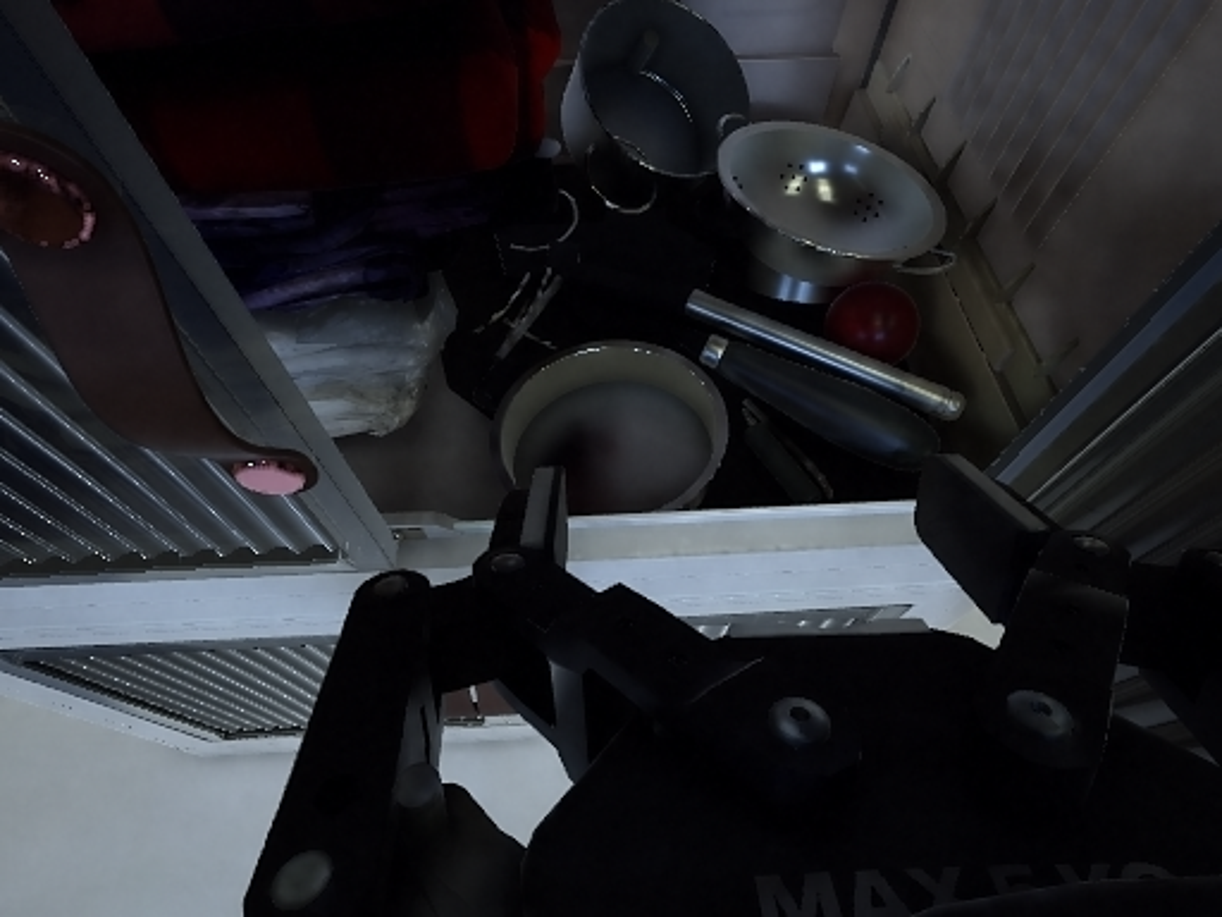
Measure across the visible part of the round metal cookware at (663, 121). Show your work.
Real span: about 8.3 cm
Endpoints: (589, 22), (706, 178)
Apparent span = sqrt((706 - 589)^2 + (178 - 22)^2) = 195 px
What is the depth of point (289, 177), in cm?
19.1
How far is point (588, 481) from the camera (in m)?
0.26
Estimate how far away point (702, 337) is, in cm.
27.4
